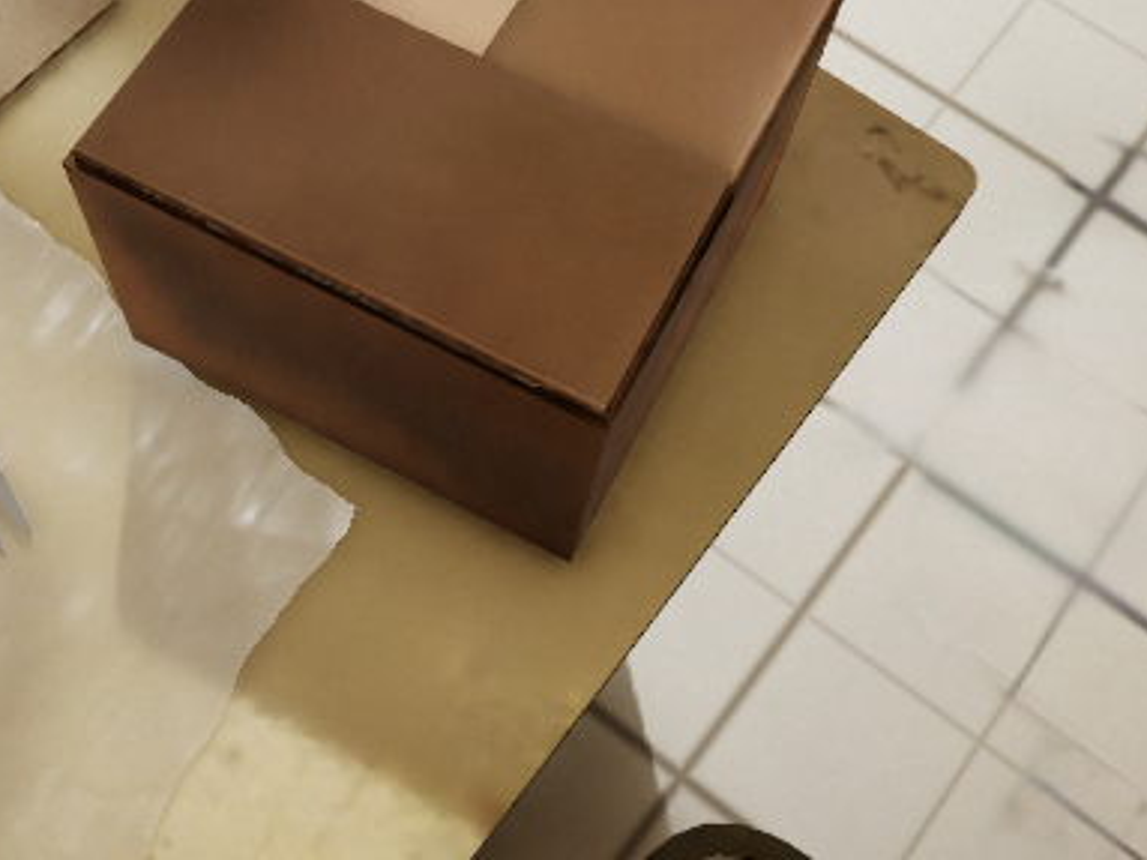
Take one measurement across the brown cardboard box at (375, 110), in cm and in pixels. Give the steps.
Real size ≈ 24.6 cm
Endpoints: (179, 10), (718, 286)
Size in the image = √((718 − 179)² + (286 − 10)²) = 606 px
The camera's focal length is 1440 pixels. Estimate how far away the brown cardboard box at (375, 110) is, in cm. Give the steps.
Depth = focal length × real size ÷ size in the image = 1440 × 24.6 ÷ 606 = 58.5 cm
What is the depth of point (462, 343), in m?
0.527
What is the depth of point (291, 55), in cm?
57.4
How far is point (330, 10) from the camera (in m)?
0.583
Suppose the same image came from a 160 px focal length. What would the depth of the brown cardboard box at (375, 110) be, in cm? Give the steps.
Depth = focal length × real size ÷ size in the image = 160 × 24.6 ÷ 606 = 6.5 cm
